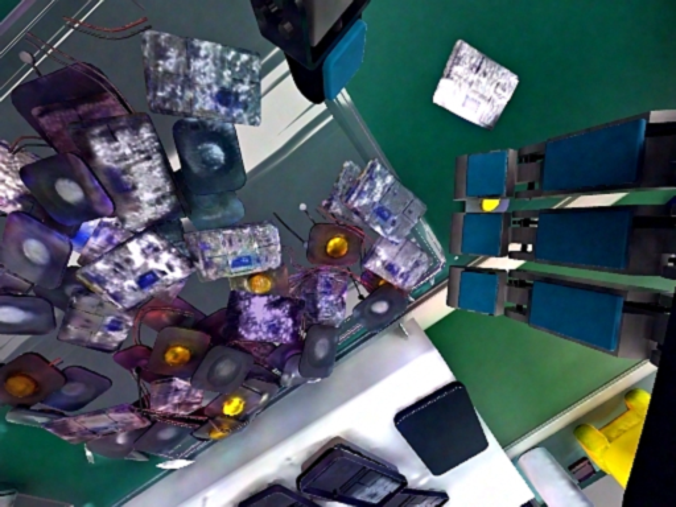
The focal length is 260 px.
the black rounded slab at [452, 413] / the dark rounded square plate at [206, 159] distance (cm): 33.1
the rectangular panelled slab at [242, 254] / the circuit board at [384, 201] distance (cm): 11.9
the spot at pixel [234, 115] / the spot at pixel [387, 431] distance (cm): 32.6
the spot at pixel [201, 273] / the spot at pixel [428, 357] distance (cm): 21.2
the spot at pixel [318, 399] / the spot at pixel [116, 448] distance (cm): 19.4
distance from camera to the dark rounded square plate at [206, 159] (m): 0.166
